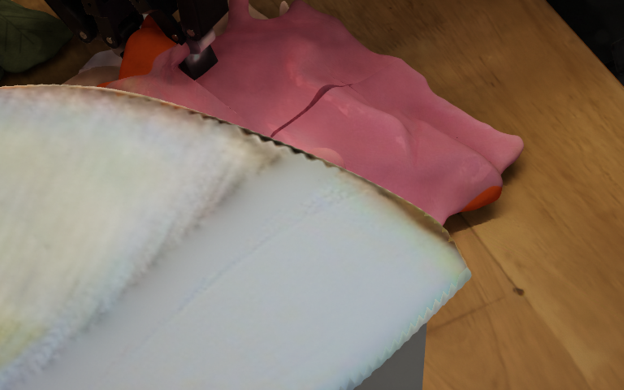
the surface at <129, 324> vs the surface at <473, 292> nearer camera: the surface at <129, 324>
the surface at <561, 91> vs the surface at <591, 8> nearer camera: the surface at <561, 91>
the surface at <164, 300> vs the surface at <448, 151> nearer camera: the surface at <164, 300>
